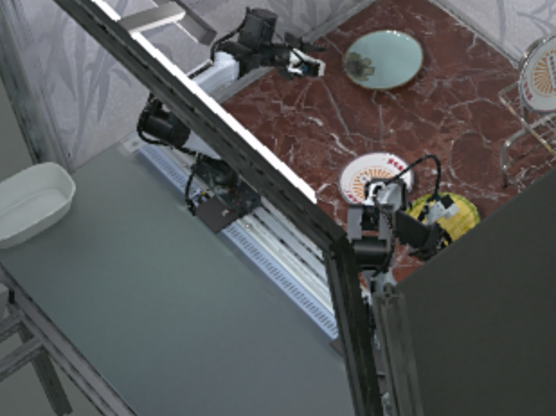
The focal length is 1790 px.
[request] Does the light green plate at (389, 56) measure wider than 9 cm across? (yes/no)
[reply] Yes
[request] Depth reading at the light green plate at (389, 56)?
[reply] About 444 cm
